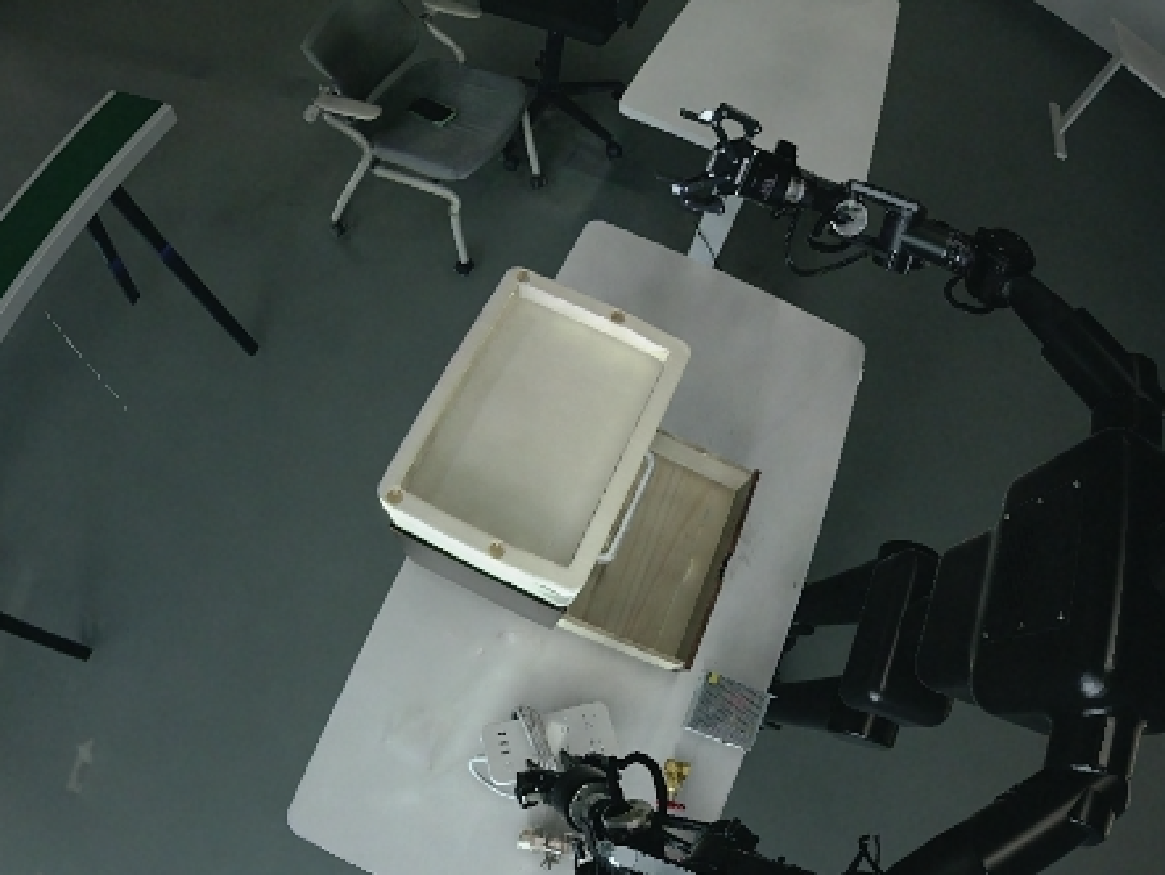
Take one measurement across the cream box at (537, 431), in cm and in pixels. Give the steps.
Actual size ≈ 25.1 cm
Edge pixels: (437, 382), (632, 479)
Size in pixels = √((632 − 437)² + (479 − 382)²) = 218 px
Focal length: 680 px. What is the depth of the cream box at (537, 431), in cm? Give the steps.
Depth = focal length × actual size / size in pixels = 680 × 25.1 / 218 = 78.3 cm
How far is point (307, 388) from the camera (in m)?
1.860
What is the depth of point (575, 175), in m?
2.264
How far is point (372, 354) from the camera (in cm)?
192.5
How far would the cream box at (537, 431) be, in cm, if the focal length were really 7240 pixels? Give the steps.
Depth = focal length × actual size / size in pixels = 7240 × 25.1 / 218 = 833.6 cm
